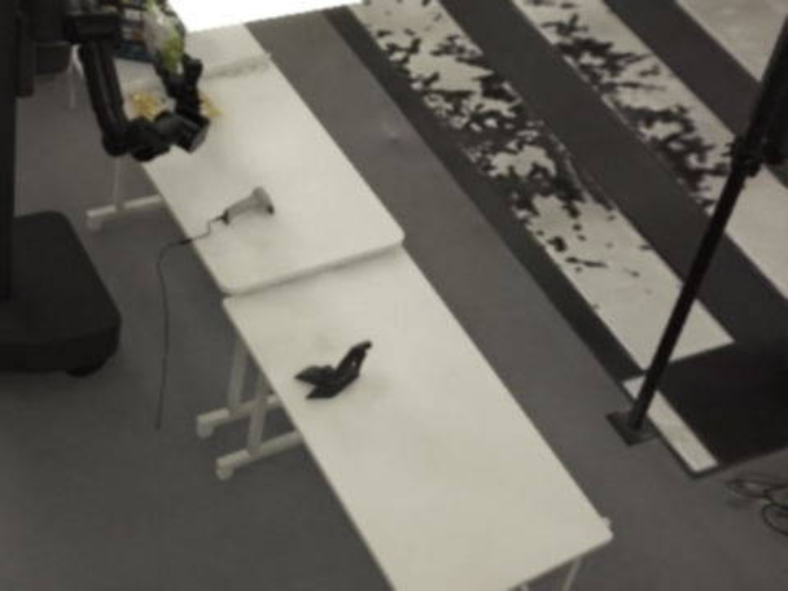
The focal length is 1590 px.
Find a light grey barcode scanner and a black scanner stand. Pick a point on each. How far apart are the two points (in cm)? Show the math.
Light grey barcode scanner: at (260, 197), depth: about 455.7 cm
Black scanner stand: at (330, 376), depth: about 417.6 cm
Offset across the image: about 52.7 cm
Depth offset = 455.7 - 417.6 = 38.1 cm
Distance = sqrt(offset across the image^2 + depth offset^2) = sqrt(52.7^2 + 38.1^2) = 65.0 cm
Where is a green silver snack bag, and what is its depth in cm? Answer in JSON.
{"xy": [155, 36], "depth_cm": 451.3}
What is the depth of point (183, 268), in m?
5.500
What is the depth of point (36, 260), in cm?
503.1
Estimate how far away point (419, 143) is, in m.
6.139
